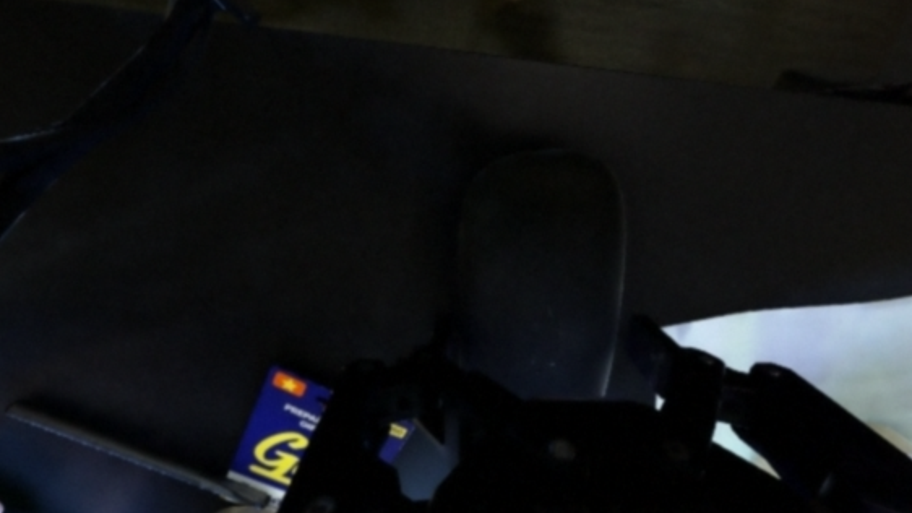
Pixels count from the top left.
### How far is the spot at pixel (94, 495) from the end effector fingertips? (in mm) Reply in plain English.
Distance from the fingertips to the spot at pixel (94, 495): 337 millimetres.

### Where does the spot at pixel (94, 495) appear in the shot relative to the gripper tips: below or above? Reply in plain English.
The spot at pixel (94, 495) appears below the gripper tips in the shot.

